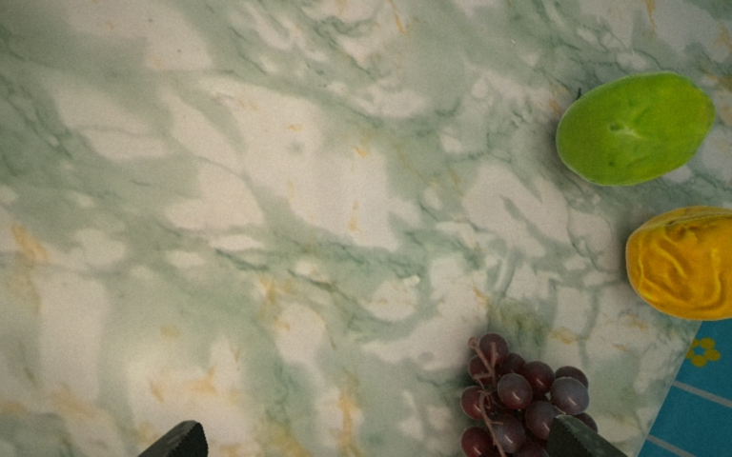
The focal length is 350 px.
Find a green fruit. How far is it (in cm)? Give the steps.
Pixel: (624, 139)
Endpoints: (617, 79), (654, 178)
Size in pixels = √((654 − 617)² + (178 − 79)²) = 106 px
Physical size ≈ 6.1 cm
Distance from the camera = focal length × physical size / size in pixels = 350 × 6.1 / 106 = 20.1 cm
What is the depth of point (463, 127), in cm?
22.0
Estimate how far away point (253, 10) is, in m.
0.182
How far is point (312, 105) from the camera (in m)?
0.192
